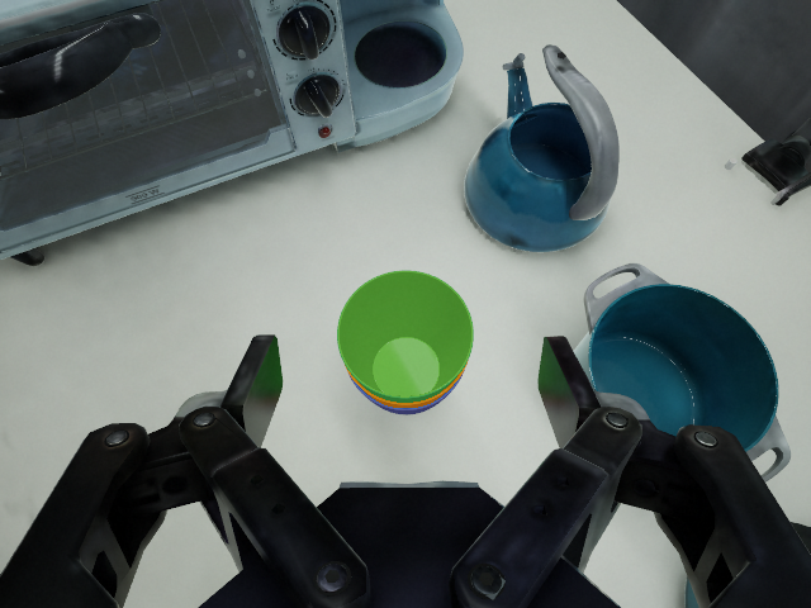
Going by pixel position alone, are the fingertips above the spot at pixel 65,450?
Yes.
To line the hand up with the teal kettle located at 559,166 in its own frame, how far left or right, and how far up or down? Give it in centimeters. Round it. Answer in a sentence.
In the gripper frame, pointing the fingers straight at the teal kettle located at 559,166 calls for a shift of 14 cm to the right and 2 cm down.
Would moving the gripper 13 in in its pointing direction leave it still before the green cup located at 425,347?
No.
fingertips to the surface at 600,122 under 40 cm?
Yes.
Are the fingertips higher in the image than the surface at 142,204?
No.
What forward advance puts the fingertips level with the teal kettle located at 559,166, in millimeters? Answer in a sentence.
The along-axis distance from the fingertips to the teal kettle located at 559,166 works out to 321 mm.
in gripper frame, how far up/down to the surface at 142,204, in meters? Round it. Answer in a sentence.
The up/down offset of the surface at 142,204 from the tool axis, in the tool frame, is 0.03 m down.
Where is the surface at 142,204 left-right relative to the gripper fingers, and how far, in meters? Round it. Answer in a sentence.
In the left-right direction, the surface at 142,204 is displaced from the claw by 0.21 m to the left.
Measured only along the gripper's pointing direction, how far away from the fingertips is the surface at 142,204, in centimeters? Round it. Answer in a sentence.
Only counting the approach direction, the surface at 142,204 is forward of the fingertip plane by 25 cm.
